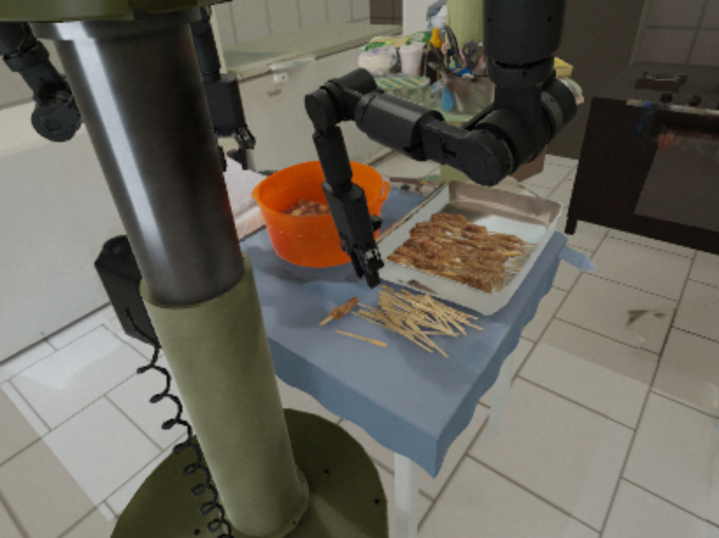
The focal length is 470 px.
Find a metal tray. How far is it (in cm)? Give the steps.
Pixel: (532, 225)
Opposite edges: (401, 216), (534, 262)
Apparent span = √((534 − 401)² + (262 − 216)²) = 141 px
Actual span ≈ 31.7 cm
Distance = focal length × actual span / apparent span = 470 × 31.7 / 141 = 105.7 cm
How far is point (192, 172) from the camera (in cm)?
53.8
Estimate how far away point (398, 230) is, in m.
1.093
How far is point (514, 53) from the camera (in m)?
0.433
